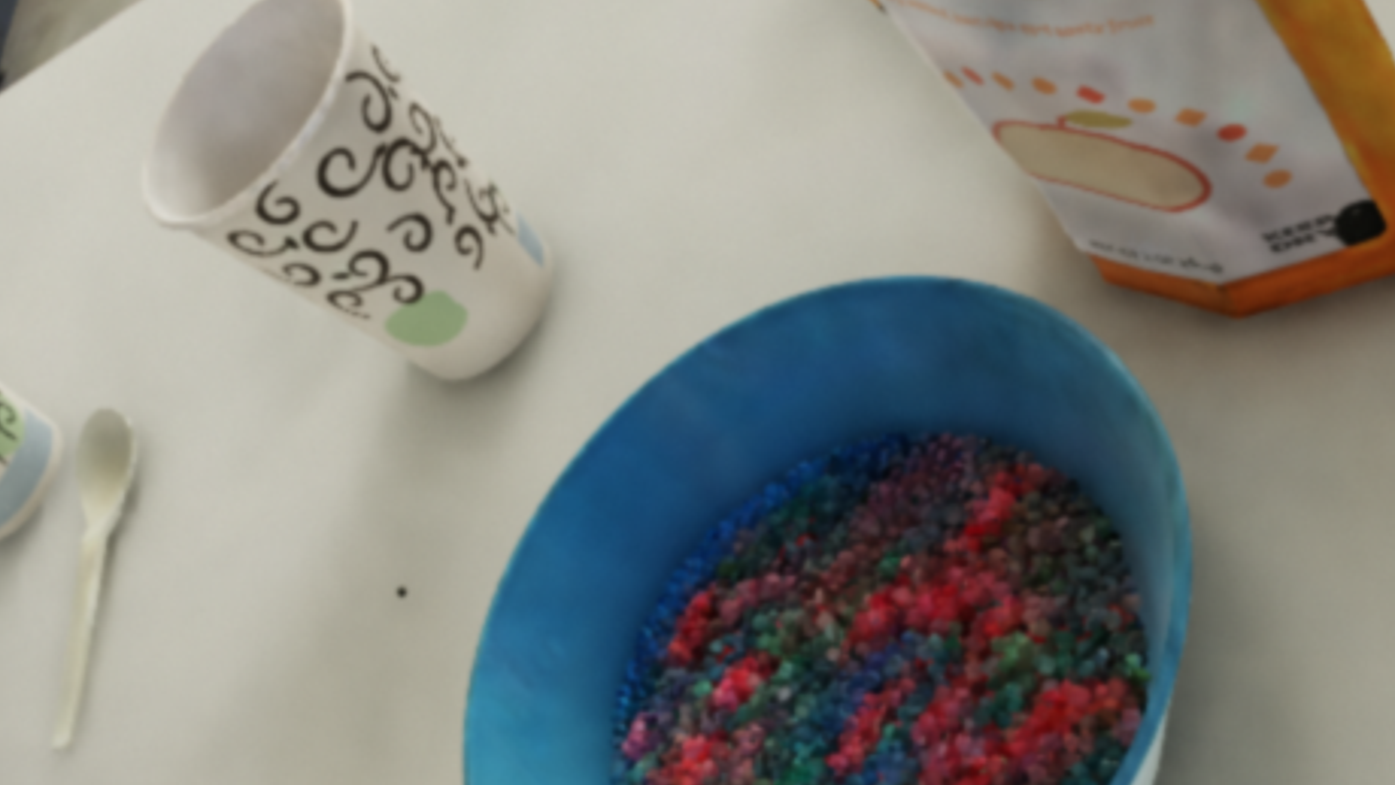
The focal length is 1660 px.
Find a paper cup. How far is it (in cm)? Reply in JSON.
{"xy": [322, 198], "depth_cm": 48.2}
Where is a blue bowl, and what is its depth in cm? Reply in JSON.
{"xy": [635, 537], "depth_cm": 42.3}
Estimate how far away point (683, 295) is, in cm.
51.8
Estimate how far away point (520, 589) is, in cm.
41.3
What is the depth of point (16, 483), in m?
0.694
